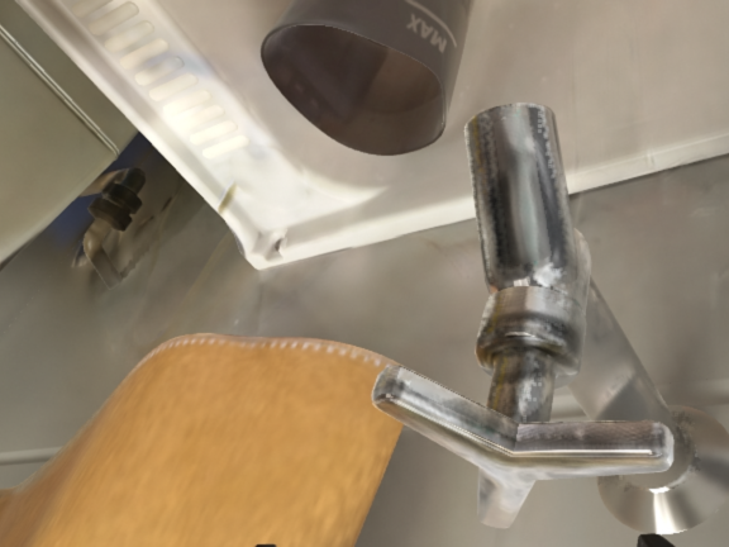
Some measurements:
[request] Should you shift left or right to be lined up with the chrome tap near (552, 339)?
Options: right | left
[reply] right
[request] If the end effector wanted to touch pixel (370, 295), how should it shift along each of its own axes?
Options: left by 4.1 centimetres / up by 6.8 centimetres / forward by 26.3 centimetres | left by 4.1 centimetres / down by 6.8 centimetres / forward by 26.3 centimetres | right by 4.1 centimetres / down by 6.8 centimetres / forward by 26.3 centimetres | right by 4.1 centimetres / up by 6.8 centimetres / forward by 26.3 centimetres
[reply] left by 4.1 centimetres / down by 6.8 centimetres / forward by 26.3 centimetres
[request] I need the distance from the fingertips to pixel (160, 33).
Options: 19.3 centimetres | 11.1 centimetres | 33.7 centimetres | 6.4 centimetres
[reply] 33.7 centimetres
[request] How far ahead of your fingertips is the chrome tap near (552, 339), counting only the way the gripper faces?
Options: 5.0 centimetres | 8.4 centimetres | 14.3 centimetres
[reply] 5.0 centimetres
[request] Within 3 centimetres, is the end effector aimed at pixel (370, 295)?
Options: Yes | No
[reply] No
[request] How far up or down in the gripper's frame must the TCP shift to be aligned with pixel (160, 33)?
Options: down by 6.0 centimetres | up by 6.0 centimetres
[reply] up by 6.0 centimetres
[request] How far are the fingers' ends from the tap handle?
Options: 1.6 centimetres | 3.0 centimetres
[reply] 3.0 centimetres
